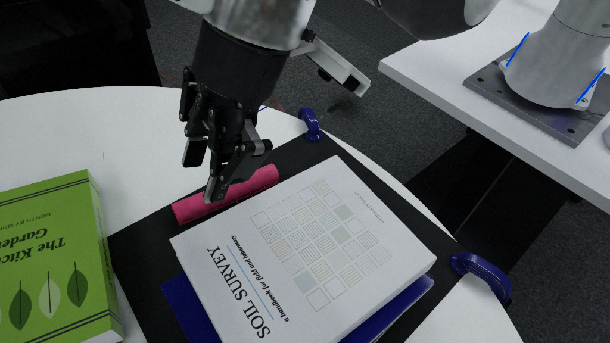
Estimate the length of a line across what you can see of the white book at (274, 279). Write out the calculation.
True size ~ 23.5 cm
Endpoints: (207, 314), (397, 217)
Size in pixels = sqrt((397 - 207)**2 + (314 - 217)**2) = 213 px
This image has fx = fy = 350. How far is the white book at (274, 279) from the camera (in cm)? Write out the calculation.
Depth = focal length * true size / size in pixels = 350 * 23.5 / 213 = 38.6 cm
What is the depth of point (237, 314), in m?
0.341
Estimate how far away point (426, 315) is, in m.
0.468
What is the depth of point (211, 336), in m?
0.360
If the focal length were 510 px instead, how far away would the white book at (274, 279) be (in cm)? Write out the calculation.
Depth = focal length * true size / size in pixels = 510 * 23.5 / 213 = 56.3 cm
